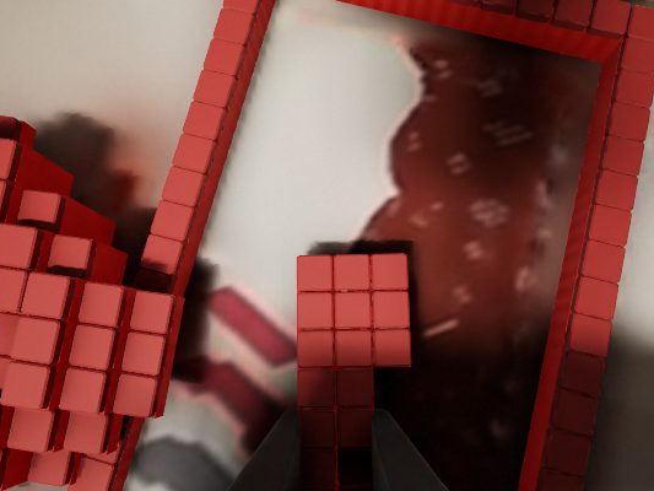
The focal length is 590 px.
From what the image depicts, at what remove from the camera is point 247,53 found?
0.123m

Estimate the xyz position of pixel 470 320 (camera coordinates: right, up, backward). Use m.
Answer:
(0.029, -0.015, -0.120)

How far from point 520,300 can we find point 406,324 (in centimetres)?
2.8

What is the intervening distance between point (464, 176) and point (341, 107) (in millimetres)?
30

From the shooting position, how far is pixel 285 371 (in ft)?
0.389

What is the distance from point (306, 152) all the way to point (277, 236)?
19 millimetres

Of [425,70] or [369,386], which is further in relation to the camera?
[425,70]

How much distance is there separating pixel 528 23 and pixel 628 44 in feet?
0.065

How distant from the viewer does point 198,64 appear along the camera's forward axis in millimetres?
132

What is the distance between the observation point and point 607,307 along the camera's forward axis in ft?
0.355

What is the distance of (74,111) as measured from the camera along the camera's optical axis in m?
0.131

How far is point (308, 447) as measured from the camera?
10.6 centimetres

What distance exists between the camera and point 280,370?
0.118 metres

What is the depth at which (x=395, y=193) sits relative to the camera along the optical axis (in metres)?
0.125

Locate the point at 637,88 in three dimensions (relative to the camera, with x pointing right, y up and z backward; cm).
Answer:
(6.0, 3.0, -11.5)
